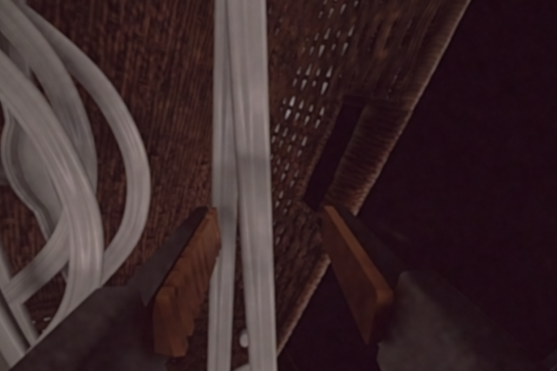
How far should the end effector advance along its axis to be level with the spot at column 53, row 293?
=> 7.4 cm.
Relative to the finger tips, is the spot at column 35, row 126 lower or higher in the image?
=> Higher.
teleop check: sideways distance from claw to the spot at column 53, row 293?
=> Left by 17.8 cm.
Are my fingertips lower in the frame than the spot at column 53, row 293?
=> No.
